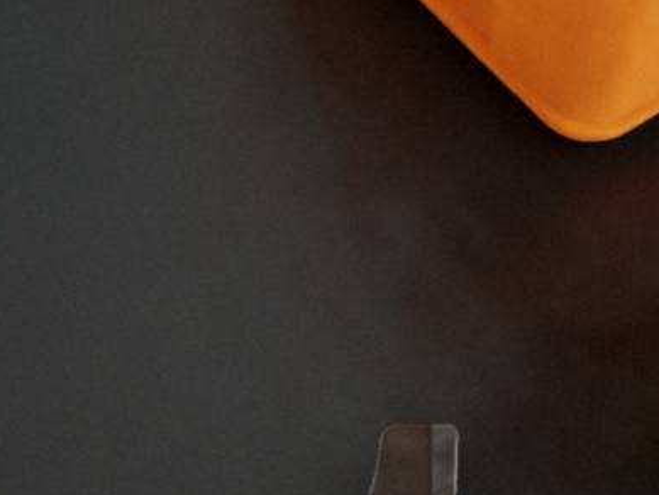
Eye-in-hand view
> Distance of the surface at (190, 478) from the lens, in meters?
0.180
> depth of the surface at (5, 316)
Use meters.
0.198
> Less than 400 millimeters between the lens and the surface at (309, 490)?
yes
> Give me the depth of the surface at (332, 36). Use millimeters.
234
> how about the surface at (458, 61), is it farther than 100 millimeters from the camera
yes
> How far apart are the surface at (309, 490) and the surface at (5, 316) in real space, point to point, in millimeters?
65
